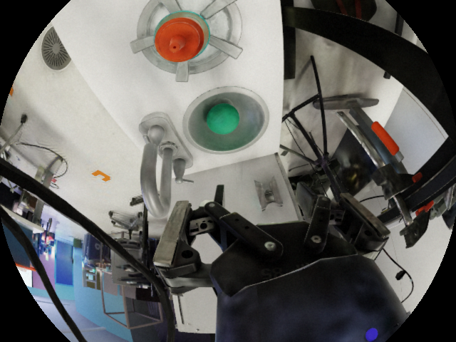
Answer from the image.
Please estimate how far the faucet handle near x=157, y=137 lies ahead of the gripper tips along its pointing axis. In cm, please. 8.1cm
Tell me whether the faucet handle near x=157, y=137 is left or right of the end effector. left
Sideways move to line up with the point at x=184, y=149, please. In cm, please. left: 12.4cm
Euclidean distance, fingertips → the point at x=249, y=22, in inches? 8.4in
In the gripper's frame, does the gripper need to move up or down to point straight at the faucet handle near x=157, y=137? up
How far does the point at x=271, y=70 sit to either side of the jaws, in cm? right: 3.1cm
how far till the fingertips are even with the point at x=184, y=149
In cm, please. 14.8cm
